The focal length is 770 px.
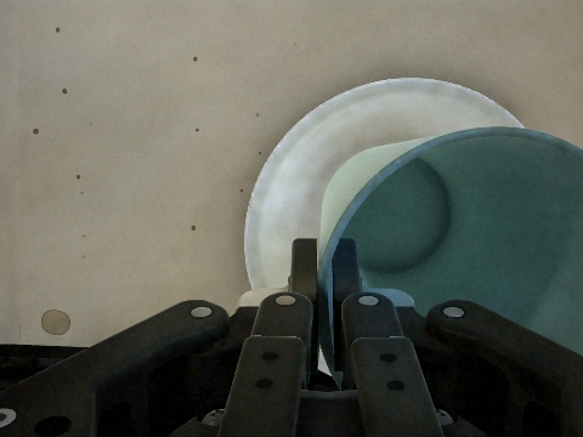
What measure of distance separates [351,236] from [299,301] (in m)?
0.147

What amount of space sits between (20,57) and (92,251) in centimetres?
9.0

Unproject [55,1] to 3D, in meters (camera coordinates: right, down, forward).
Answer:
(-0.099, -0.091, 0.326)

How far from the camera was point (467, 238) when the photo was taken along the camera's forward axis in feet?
0.981

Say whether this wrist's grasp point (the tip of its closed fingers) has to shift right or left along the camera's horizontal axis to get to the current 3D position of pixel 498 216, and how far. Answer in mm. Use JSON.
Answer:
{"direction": "right", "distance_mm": 64}

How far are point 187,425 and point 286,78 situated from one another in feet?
0.747

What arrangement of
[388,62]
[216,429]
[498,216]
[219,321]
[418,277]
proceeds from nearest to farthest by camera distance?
[216,429] → [219,321] → [498,216] → [418,277] → [388,62]

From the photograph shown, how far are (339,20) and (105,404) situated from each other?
0.232m

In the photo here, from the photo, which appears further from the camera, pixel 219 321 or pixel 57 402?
pixel 219 321

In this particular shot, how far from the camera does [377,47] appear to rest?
0.340 m

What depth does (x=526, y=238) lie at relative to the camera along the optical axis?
25.5cm

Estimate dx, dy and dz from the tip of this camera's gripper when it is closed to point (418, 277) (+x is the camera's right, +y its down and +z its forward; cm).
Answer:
(4.2, 0.9, 9.2)

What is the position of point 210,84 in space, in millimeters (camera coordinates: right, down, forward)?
(-35, -59, 339)

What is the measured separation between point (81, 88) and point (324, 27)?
0.108m

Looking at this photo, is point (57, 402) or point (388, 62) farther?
point (388, 62)

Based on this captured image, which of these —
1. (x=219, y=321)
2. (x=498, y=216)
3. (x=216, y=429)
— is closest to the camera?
(x=216, y=429)

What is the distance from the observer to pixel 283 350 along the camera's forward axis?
0.144 meters

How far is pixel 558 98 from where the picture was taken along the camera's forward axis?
0.350 metres

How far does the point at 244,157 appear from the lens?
347 millimetres

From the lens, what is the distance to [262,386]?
133 millimetres

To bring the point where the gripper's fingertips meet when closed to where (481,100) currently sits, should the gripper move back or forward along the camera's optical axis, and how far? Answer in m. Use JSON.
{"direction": "forward", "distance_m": 0.096}

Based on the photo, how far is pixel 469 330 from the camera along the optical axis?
158 mm

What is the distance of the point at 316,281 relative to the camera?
0.187 meters

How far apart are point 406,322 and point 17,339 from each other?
0.243 metres

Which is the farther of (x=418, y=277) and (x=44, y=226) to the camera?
(x=44, y=226)

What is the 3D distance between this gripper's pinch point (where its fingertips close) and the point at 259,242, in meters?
0.109

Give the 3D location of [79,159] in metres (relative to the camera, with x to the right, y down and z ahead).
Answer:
(-0.093, -0.026, 0.342)
